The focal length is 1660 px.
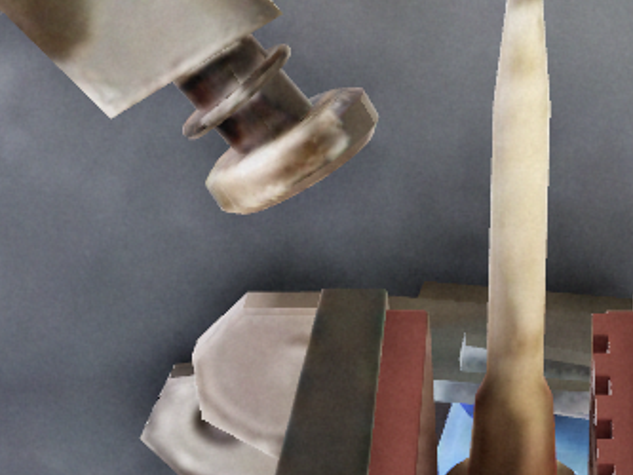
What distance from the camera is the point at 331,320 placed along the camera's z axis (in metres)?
0.115

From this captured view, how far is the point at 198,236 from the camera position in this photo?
20.7 cm

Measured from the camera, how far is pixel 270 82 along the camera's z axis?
0.549 feet

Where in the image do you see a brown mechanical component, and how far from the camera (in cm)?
(128, 18), 16.0 cm

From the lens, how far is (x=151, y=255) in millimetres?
209

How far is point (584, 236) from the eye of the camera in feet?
0.668

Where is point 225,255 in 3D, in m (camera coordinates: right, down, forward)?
(-0.011, 0.002, 0.208)

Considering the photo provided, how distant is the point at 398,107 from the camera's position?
7.89 inches

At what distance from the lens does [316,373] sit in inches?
4.38

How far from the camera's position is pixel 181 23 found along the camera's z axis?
16.1cm

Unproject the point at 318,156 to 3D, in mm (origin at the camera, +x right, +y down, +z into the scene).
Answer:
(0, -8, 163)
